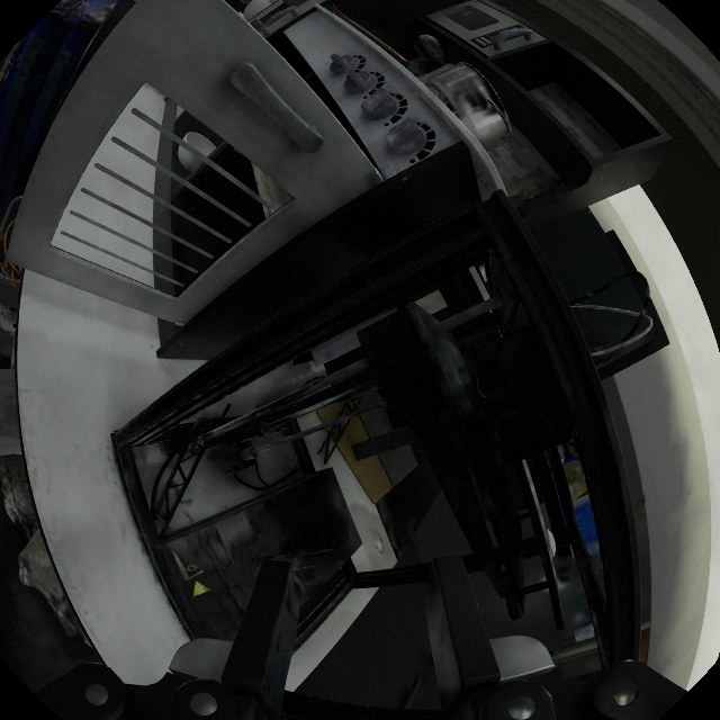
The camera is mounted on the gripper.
does the toy oven door at (143, 176) sit further than 3.7 inches away from the lens
Answer in JSON.
Answer: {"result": true}
Depth-wise, the spot at pixel (368, 68) or the spot at pixel (183, 81): which comes first? Answer in JSON.
Answer: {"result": "spot at pixel (183, 81)"}
What's the range from the camera to the cardboard at (349, 435) in inches? Answer in JSON.
Answer: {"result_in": 34.1}
Which is nearer in depth, the spot at pixel (189, 407) or the spot at pixel (295, 243)? Answer in JSON.
Answer: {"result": "spot at pixel (189, 407)"}
